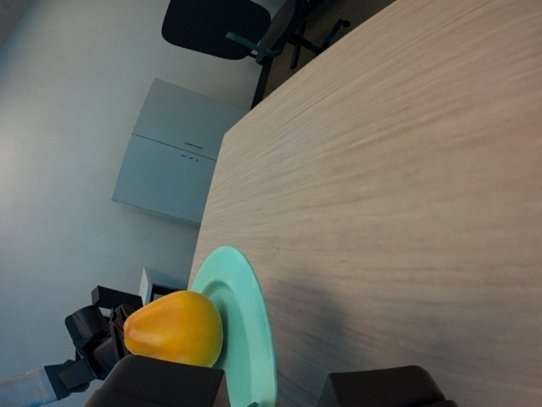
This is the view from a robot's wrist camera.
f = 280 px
How far from the camera would you say the spot at pixel (x=141, y=192) is? Answer in a sentence. The distance from the camera to the spot at pixel (x=141, y=192) is 1831 mm.
How far from the camera would you say the spot at pixel (x=480, y=229) is? Answer in a sentence. The distance from the camera to the spot at pixel (x=480, y=229) is 158 mm.
How far from the camera would you say the spot at pixel (x=440, y=147) is? Answer in a sentence. The distance from the camera to the spot at pixel (x=440, y=147) is 205 mm.
How far from the camera would you say the spot at pixel (x=154, y=171) is? Answer in a sentence. The distance from the camera to the spot at pixel (x=154, y=171) is 1886 mm.
